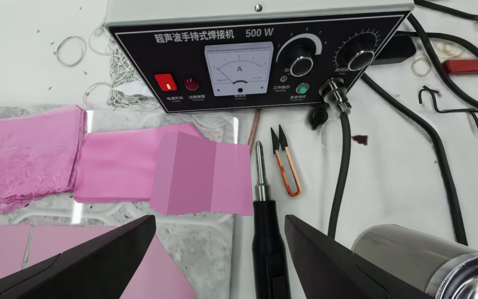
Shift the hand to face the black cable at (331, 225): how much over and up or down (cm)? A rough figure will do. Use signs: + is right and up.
12, -6
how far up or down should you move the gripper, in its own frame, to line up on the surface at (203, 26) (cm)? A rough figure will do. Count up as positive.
14
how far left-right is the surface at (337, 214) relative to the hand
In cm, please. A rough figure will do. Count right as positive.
12
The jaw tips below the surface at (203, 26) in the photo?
yes
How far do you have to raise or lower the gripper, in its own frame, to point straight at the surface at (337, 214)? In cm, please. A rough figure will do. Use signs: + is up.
-5
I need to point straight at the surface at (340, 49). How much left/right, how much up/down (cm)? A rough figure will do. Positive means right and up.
11, 13
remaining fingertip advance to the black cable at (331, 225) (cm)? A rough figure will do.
8
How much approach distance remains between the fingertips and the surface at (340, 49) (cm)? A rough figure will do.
9
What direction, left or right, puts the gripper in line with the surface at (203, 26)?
left
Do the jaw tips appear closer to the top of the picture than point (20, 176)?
no
